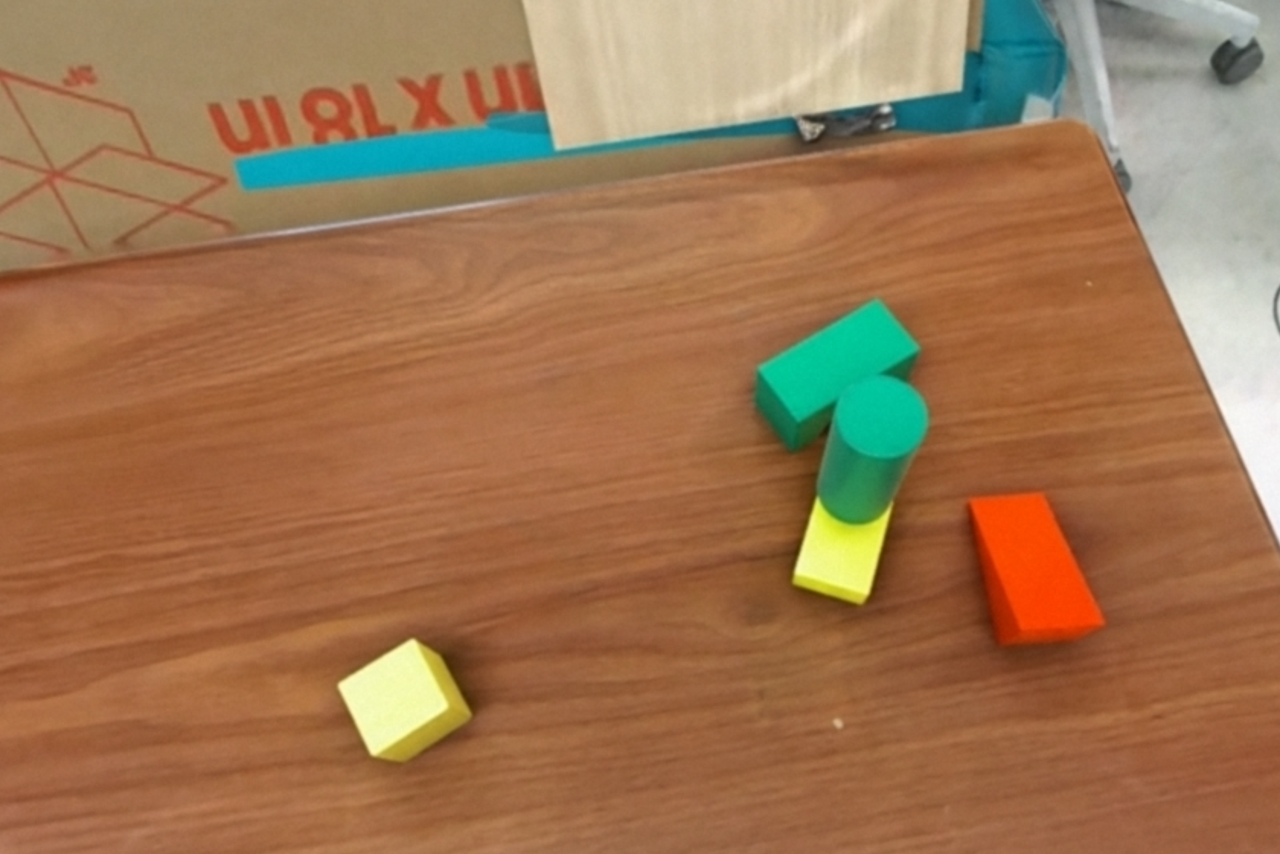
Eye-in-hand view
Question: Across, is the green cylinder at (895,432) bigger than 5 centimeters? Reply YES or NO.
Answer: NO.

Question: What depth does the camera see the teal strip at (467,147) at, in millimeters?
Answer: 421 millimeters.

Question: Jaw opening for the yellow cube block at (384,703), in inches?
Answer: 1.5 inches.

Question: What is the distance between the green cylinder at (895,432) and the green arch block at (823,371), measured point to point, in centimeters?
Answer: 7.0 centimeters.

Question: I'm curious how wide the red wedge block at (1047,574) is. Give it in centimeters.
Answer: 3.3 centimeters.

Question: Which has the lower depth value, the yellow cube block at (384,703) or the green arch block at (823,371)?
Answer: The yellow cube block.

